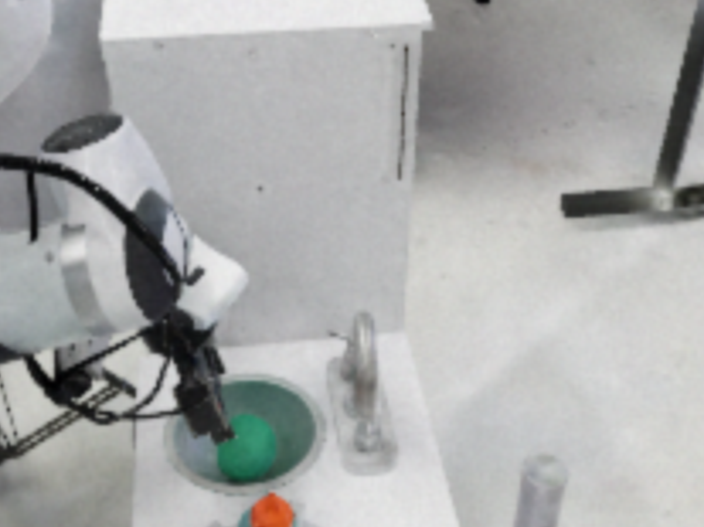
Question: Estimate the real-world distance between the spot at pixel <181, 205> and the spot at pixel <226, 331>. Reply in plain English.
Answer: approx 7.0 inches

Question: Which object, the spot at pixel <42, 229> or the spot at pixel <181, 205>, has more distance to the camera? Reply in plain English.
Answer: It's the spot at pixel <181, 205>.

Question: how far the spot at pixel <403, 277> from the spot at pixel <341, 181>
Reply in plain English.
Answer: Roughly 5.8 inches in a straight line.

